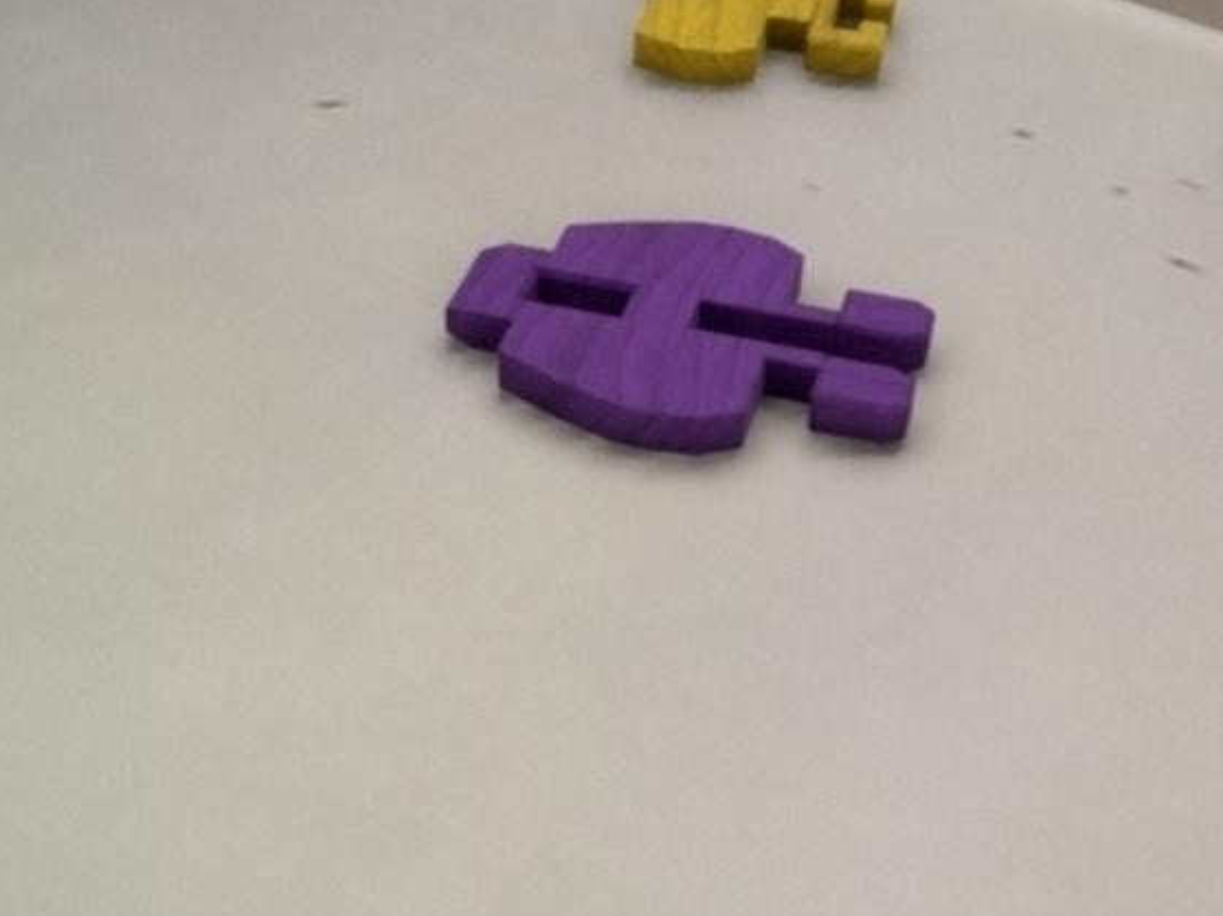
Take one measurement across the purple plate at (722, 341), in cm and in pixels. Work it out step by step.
Actual size ≈ 7.2 cm
Edge pixels: (443, 310), (926, 364)
Size in the image = √((926 - 443)² + (364 - 310)²) = 486 px
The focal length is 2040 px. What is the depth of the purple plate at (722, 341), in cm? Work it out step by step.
Distance from the camera = focal length · actual size / size in the image = 2040 · 7.2 / 486 = 30.2 cm
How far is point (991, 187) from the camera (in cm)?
35.5
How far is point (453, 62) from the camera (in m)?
0.372
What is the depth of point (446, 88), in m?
0.364
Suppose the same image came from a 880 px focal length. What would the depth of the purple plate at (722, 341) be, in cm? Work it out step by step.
Distance from the camera = focal length · actual size / size in the image = 880 · 7.2 / 486 = 13.0 cm
